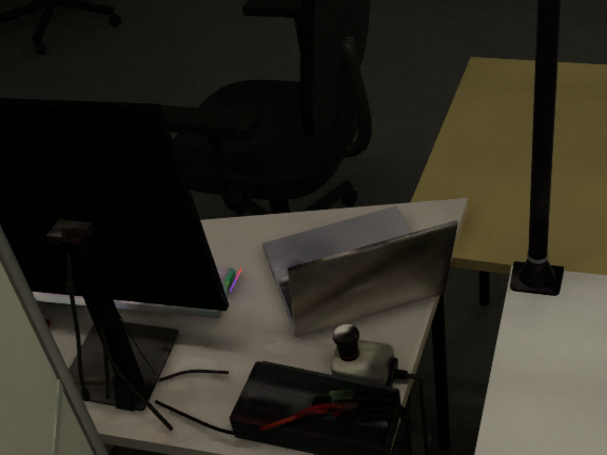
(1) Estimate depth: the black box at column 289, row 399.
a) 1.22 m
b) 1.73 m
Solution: a) 1.22 m
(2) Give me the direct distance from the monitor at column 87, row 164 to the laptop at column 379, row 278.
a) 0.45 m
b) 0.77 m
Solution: a) 0.45 m
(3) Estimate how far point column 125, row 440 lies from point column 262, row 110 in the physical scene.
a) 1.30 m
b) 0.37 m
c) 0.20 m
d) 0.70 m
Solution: a) 1.30 m
